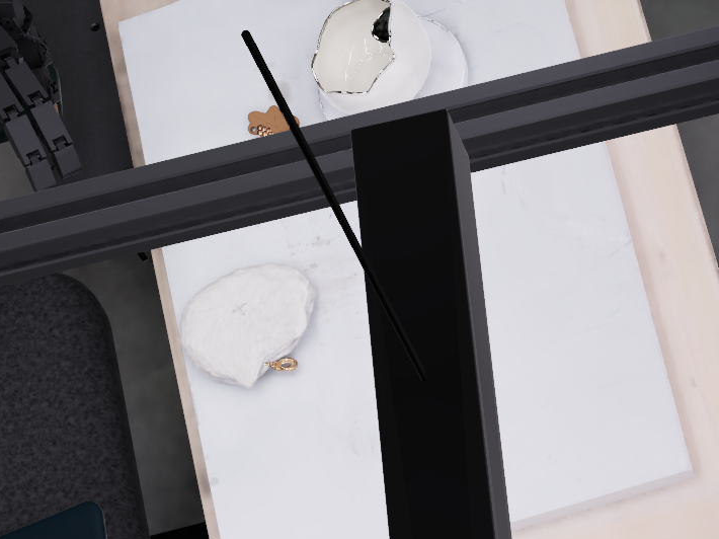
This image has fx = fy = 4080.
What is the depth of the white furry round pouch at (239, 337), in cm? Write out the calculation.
Physical size ≈ 14.1 cm
Edge pixels: (227, 383), (260, 264)
Size in the image = √((260 − 227)² + (383 − 264)²) = 123 px
Distance from the camera = focal length × physical size ÷ size in the image = 4080 × 14.1 ÷ 123 = 467.7 cm
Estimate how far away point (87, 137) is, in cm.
494.0
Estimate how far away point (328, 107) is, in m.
4.553
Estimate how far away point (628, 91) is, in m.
2.523
